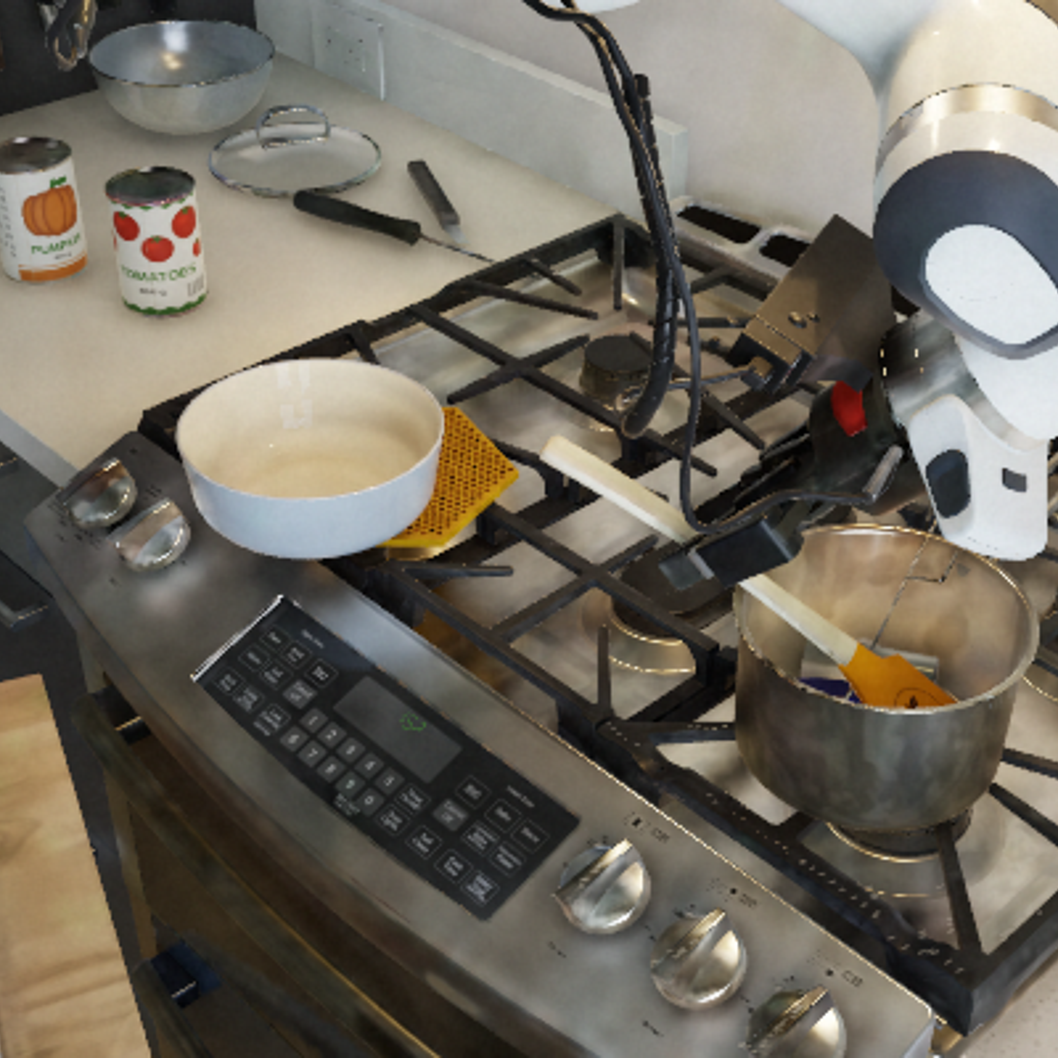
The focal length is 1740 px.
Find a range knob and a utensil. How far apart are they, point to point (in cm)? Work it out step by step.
Range knob: at (604, 890), depth ≈ 95.7 cm
Utensil: at (858, 667), depth ≈ 99.0 cm
Difference in the image plane ≈ 18.7 cm
Depth difference = 99.0 − 95.7 = 3.3 cm
Straight-line distance = √(difference in the image plane² + depth difference²) = √(18.7² + 3.3²) = 19.0 cm
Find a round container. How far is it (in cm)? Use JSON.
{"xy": [353, 485], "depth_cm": 123.0}
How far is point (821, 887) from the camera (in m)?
0.950
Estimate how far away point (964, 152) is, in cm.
73.6
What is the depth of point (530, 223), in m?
1.704
